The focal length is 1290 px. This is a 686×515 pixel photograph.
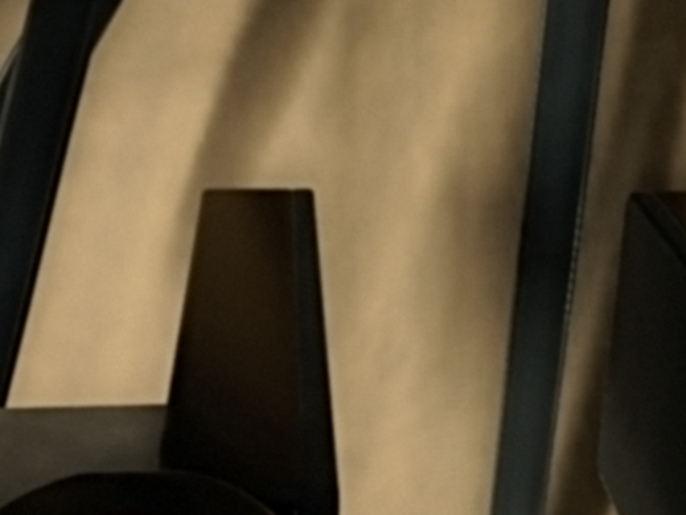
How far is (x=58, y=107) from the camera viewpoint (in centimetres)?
7.8

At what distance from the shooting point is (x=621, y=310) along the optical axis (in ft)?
0.281

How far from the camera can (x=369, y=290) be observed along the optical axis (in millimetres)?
108

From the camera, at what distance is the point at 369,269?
0.350 feet

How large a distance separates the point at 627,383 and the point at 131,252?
0.140 feet

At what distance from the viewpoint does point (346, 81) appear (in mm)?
100

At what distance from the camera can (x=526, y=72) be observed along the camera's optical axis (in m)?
0.100

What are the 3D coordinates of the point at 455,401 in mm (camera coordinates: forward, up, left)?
(112, -12, -10)

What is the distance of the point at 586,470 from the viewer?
4.52 inches

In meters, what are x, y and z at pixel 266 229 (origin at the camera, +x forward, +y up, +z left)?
(0.076, 0.002, 0.005)

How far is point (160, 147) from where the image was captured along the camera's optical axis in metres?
0.102

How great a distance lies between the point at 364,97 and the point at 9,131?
3.3 cm

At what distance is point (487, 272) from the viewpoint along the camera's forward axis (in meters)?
0.107

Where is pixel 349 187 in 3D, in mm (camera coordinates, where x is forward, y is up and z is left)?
(104, 6, -1)
